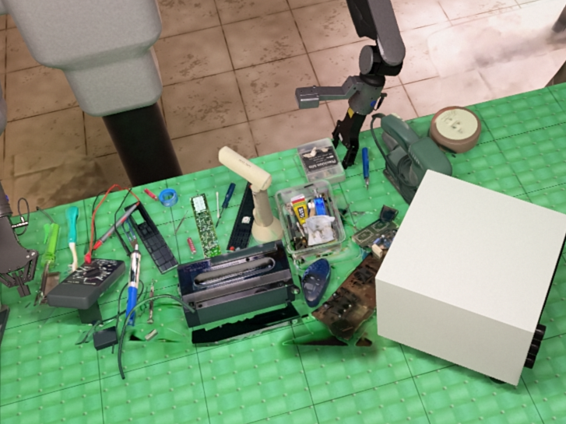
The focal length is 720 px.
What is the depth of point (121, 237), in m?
1.55
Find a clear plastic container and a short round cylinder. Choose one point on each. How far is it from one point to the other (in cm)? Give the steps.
Clear plastic container: at (282, 196), depth ≈ 157.9 cm
Short round cylinder: at (456, 138), depth ≈ 162.9 cm
Gap across the image ≈ 41.2 cm
Depth gap = 162.9 - 157.9 = 5.0 cm
Total distance = sqrt(gap across the image^2 + depth gap^2) = sqrt(41.2^2 + 5.0^2) = 41.5 cm
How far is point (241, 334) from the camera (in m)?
1.38
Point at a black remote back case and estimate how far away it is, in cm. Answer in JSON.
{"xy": [159, 247], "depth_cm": 154.9}
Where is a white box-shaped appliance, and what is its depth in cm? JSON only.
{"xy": [486, 304], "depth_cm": 112.5}
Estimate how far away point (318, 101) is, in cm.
148.3
